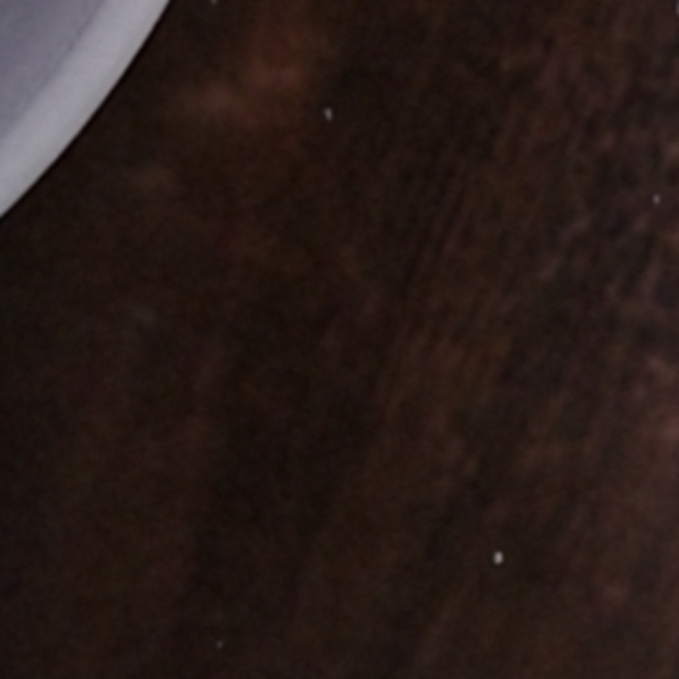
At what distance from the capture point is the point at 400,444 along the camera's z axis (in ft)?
0.428

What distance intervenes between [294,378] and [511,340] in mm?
20

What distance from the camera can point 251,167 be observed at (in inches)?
4.99

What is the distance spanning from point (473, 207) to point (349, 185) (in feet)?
0.037

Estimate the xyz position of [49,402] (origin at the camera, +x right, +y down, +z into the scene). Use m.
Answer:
(-0.027, 0.006, 0.132)

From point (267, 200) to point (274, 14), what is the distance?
0.63 inches

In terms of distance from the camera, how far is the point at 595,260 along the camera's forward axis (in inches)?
4.97

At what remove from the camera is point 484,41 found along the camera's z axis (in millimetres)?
123

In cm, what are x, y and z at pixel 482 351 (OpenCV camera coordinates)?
(1.3, 0.1, 12.8)

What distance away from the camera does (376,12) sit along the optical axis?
0.124 m

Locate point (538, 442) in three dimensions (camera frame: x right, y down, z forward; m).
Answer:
(0.019, 0.010, 0.130)

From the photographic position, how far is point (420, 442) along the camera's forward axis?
0.130m

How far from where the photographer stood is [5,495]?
0.134 m

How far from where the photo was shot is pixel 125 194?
0.128 meters

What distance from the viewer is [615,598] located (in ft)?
0.434

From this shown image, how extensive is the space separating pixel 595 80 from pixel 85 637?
0.071 m
